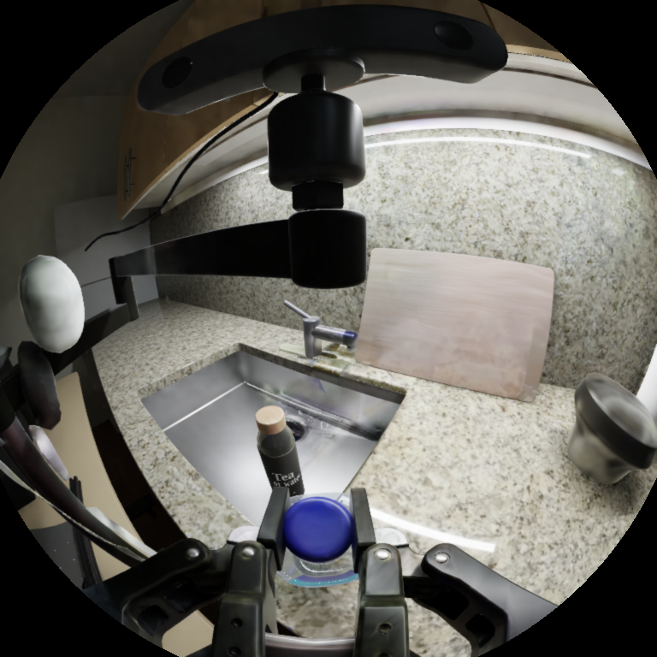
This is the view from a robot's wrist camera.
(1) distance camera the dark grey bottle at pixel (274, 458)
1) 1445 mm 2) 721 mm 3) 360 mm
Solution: 3
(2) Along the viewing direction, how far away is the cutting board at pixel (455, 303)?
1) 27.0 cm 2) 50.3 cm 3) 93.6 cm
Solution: 2
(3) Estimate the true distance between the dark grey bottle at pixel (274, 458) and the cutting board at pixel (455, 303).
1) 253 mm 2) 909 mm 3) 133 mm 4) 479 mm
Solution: 4
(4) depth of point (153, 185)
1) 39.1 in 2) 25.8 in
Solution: 2
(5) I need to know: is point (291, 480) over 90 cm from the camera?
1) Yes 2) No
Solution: 2
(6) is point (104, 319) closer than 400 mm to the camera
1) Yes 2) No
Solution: 1
